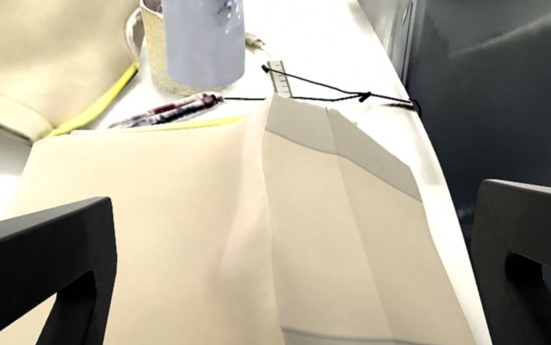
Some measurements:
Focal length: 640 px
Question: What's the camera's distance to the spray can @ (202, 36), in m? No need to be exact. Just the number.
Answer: 0.30

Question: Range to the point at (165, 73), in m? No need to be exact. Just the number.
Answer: 0.61

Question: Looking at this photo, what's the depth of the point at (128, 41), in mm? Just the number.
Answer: 648

